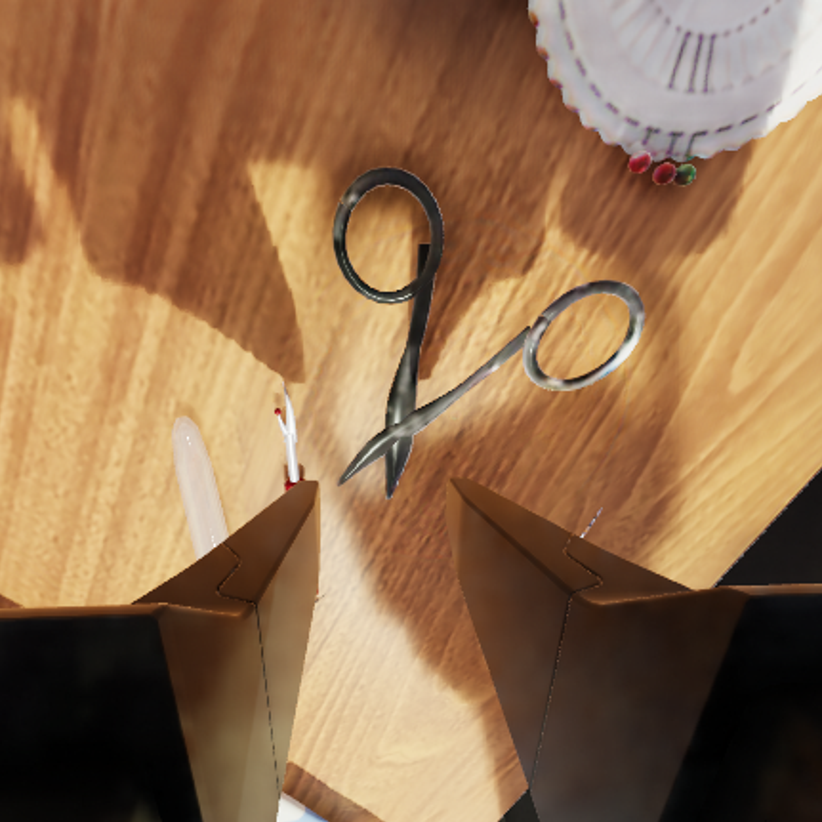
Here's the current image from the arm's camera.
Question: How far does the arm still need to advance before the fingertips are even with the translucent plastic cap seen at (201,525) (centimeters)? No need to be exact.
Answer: 2 centimeters forward.

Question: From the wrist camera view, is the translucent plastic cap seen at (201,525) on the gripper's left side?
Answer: yes

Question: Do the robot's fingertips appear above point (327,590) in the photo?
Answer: Yes.

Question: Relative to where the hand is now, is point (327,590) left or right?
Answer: Looks like left.

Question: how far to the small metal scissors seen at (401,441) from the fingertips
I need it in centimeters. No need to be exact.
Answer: The gap is 3 centimeters.

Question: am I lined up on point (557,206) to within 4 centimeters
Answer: no

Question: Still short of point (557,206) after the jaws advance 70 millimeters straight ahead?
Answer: no

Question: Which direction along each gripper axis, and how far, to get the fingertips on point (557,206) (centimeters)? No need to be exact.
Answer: The gripper should go 4 centimeters right, 6 centimeters up and 3 centimeters forward.

